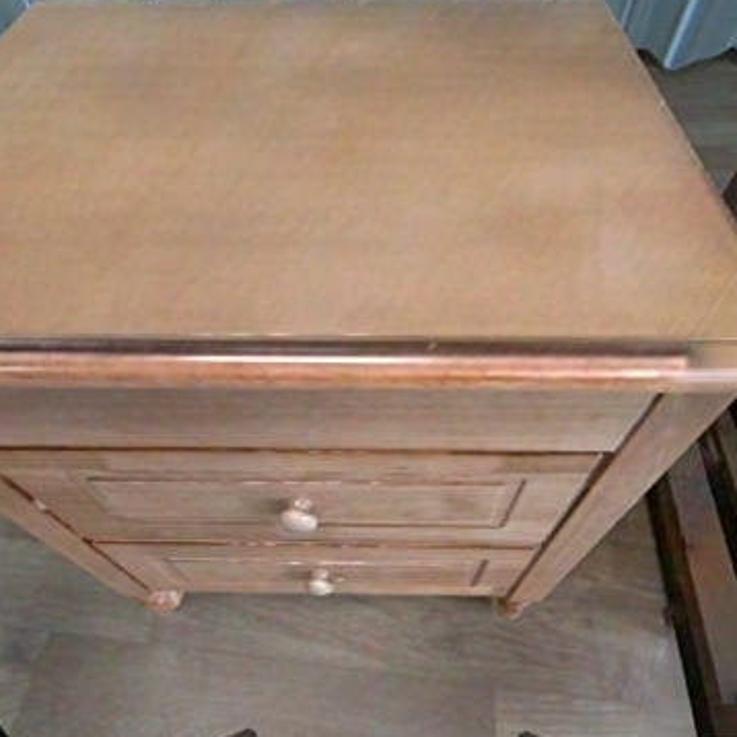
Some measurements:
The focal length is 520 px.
<question>Tell me the distance from the viewpoint to the point at column 215, row 525. Use a full sentence.</question>
<answer>The picture puts the point at column 215, row 525 at a depth of 41.0 centimeters.</answer>
<question>Could you estimate how far the light brown wooden furniture at column 211, row 482 is from the camera? Use a full sentence.</question>
<answer>The distance from the camera to the light brown wooden furniture at column 211, row 482 is 35.0 centimeters.</answer>
<question>Estimate the real-world distance between the point at column 126, row 719 and the light brown wooden furniture at column 211, row 482. Use a full sentence.</question>
<answer>Measured point to point, the point at column 126, row 719 and the light brown wooden furniture at column 211, row 482 are 43.6 centimeters apart.</answer>
<question>Tell me how far into the scene the point at column 441, row 398 sits, measured from the camera. Use a full sentence.</question>
<answer>Measured from the camera, the point at column 441, row 398 is 27.0 centimeters away.</answer>
<question>Are the camera and the point at column 215, row 624 less than 80 centimeters apart? Reply YES or NO.</question>
<answer>YES.</answer>
